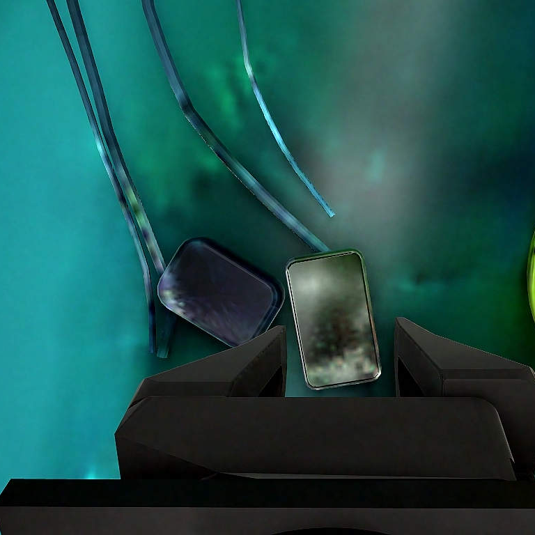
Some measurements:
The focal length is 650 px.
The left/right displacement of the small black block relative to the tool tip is 4.2 centimetres left.
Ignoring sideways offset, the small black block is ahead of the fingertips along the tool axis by 1.1 centimetres.
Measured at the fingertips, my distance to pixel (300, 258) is 2.8 centimetres.
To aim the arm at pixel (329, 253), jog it 0.4 centimetres left and 2.5 centimetres up.
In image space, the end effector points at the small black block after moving up.
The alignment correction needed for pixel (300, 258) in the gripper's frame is 1.2 centimetres left and 2.3 centimetres up.
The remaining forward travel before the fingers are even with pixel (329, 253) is 1.1 centimetres.
